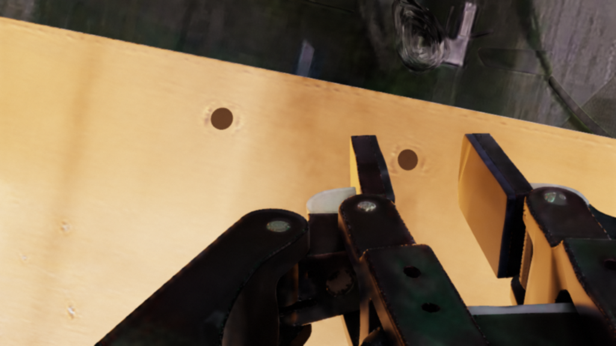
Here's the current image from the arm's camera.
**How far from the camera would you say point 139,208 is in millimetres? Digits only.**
268

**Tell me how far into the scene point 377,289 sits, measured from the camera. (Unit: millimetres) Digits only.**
95

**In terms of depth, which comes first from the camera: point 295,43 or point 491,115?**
point 491,115

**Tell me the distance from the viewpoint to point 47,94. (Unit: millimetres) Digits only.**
264

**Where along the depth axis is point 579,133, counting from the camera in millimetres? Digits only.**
267

